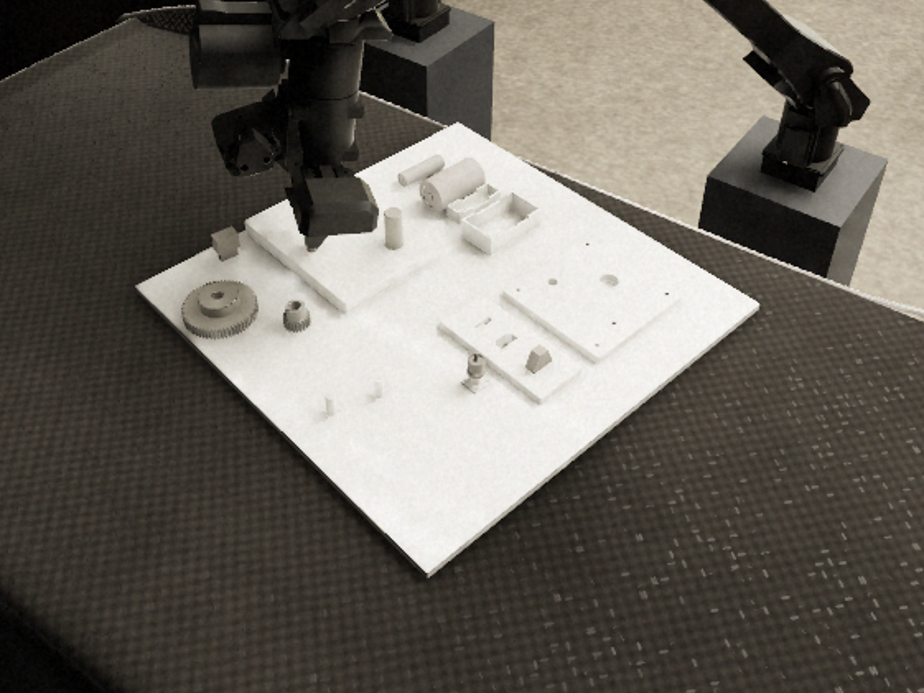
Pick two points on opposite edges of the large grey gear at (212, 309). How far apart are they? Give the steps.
True size ≈ 6.4 cm
Edge pixels: (181, 309), (258, 309)
Apparent size = 258 − 181 = 77 px
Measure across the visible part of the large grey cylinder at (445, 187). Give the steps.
True size ≈ 6.5 cm
Edge pixels: (422, 200), (482, 168)
Apparent size = √((482 − 422)² + (200 − 168)²) = 68 px
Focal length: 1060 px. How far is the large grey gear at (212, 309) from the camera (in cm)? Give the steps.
Distance from the camera = focal length × true size ÷ apparent size = 1060 × 6.4 ÷ 77 = 88.1 cm
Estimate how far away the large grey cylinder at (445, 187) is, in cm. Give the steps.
Distance from the camera = focal length × true size ÷ apparent size = 1060 × 6.5 ÷ 68 = 101.3 cm
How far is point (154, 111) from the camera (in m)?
1.16
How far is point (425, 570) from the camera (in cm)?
70.4
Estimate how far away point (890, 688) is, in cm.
65.1
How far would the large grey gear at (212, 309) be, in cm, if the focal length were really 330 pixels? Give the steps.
Distance from the camera = focal length × true size ÷ apparent size = 330 × 6.4 ÷ 77 = 27.4 cm
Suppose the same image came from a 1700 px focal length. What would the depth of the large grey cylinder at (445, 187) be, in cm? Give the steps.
Distance from the camera = focal length × true size ÷ apparent size = 1700 × 6.5 ÷ 68 = 162.5 cm
